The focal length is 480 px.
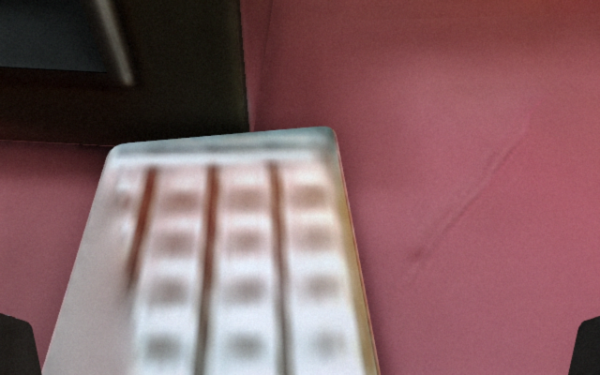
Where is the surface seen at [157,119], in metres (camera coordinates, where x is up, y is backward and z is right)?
(0.024, -0.167, -0.050)

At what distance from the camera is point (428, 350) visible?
0.141 metres

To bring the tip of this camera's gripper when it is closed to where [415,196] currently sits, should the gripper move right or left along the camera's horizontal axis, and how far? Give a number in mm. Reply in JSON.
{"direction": "right", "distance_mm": 41}

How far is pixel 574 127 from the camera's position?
0.198m

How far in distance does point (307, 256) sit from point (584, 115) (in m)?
0.146

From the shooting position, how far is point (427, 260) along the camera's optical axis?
15.9cm

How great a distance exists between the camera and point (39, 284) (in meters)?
0.149

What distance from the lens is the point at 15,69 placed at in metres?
0.150

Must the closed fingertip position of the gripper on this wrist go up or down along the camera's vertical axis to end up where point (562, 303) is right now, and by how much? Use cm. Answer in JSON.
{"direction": "down", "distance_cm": 1.9}

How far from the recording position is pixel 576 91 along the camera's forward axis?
8.31 inches

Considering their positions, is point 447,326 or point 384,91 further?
point 384,91

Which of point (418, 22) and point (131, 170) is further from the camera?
point (418, 22)

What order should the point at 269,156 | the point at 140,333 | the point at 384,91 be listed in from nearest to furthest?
the point at 140,333 → the point at 269,156 → the point at 384,91

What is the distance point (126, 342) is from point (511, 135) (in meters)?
0.161

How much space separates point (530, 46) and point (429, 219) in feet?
0.387

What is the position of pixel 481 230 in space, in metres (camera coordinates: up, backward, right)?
(-0.015, -0.167, 0.063)

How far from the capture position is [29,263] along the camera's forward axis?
152 mm

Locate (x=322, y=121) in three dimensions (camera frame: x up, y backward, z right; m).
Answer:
(0.027, -0.194, 0.009)

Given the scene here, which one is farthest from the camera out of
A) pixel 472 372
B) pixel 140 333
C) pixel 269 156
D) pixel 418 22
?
pixel 418 22

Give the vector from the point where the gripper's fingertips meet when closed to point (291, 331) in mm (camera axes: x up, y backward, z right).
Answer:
(-17, -44, -3)

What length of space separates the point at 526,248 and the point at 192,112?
0.123 metres

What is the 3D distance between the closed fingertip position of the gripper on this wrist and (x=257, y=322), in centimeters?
4.9

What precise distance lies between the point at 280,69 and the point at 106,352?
0.141 meters

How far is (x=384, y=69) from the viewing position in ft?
0.704

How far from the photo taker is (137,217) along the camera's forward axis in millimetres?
139

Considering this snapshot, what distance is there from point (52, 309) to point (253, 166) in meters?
0.075

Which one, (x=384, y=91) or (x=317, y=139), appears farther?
(x=384, y=91)
